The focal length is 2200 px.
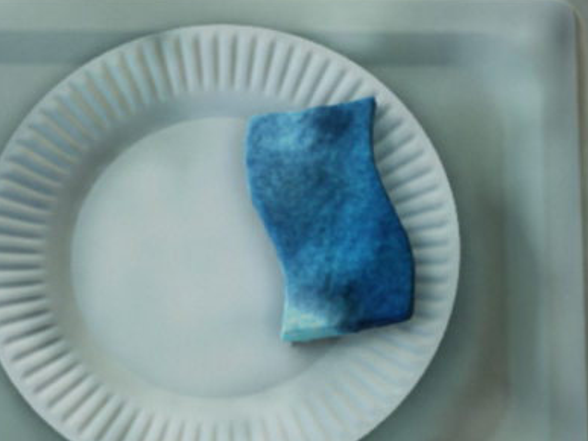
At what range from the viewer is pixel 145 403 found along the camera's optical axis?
1.010 metres

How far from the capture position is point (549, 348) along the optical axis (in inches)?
39.97

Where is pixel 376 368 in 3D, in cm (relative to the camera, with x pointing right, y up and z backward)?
(3.8, -6.8, -100.9)

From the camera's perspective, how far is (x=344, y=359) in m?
1.015

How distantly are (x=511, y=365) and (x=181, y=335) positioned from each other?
15.4cm

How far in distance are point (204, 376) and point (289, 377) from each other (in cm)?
3.9

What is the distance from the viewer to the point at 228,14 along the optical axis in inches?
42.27

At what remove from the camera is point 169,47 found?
106.0cm

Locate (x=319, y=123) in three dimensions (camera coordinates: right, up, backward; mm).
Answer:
(12, 45, -1038)

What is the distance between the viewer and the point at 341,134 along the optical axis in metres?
1.036

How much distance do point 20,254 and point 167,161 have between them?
0.083 m

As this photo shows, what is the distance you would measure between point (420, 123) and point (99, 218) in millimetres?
160

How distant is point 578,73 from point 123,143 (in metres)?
0.221

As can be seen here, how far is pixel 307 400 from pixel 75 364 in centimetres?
10.8

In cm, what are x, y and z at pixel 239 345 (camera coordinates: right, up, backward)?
(-2.5, -5.8, -102.3)

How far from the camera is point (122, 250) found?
1039 millimetres

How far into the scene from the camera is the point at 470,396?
1.014 meters

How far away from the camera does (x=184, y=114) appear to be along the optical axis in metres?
1.060
